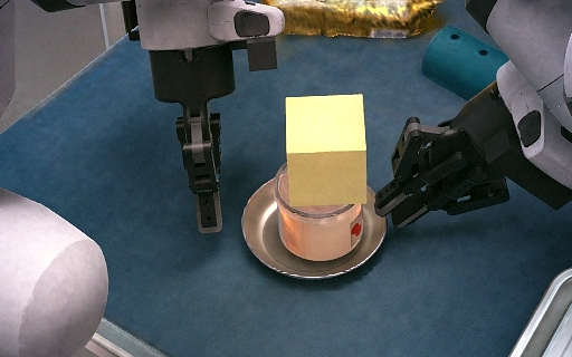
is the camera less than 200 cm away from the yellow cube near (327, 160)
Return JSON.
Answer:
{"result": true}
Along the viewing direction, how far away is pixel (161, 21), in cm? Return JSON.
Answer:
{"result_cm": 138}
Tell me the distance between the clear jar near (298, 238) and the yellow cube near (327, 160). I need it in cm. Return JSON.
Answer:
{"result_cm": 10}
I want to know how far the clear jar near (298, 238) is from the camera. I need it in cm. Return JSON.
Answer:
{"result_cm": 144}
